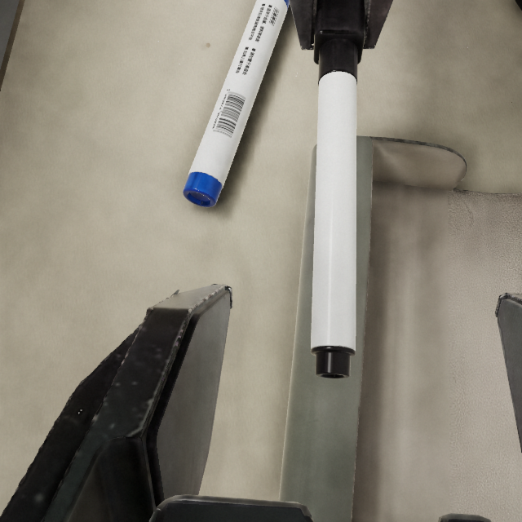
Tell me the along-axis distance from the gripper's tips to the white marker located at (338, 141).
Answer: Looks like 0.033 m.
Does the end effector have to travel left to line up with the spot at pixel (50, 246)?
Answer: Yes.
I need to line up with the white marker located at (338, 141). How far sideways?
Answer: Around 0.004 m to the left.
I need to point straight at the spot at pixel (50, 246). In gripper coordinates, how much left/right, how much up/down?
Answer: The in-plane displacement from the gripper axis to the spot at pixel (50, 246) amounts to 0.102 m to the left and 0.031 m down.
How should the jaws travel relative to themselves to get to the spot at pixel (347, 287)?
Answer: Move the gripper 0.001 m to the left, 0.001 m up and 0.007 m forward.
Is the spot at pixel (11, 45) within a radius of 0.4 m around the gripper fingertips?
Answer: Yes.
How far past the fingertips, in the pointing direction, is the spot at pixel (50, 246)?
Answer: I'd say 0.077 m.
